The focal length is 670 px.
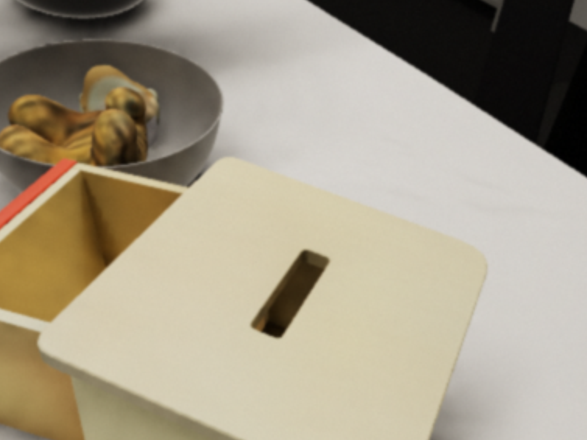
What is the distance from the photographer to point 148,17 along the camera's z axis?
73.5 centimetres

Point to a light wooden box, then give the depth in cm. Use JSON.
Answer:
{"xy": [232, 291], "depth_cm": 29.6}

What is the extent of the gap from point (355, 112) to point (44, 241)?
1.126ft

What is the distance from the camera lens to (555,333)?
43.9 cm

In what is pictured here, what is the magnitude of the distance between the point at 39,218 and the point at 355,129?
32.1 cm

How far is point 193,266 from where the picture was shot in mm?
306

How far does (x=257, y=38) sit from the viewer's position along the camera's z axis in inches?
28.59

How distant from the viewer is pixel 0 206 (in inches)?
19.36

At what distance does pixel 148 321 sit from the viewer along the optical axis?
28.0 cm

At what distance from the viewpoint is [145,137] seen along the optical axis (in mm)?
489

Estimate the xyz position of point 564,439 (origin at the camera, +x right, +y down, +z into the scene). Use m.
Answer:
(0.160, 0.130, 0.377)

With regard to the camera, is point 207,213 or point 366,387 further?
point 207,213

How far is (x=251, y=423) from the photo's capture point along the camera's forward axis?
24.7 centimetres

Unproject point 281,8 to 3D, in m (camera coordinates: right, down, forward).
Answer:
(-0.012, -0.247, 0.789)

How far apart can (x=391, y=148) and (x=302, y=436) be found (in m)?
0.385

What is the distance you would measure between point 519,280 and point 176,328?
11.46 inches
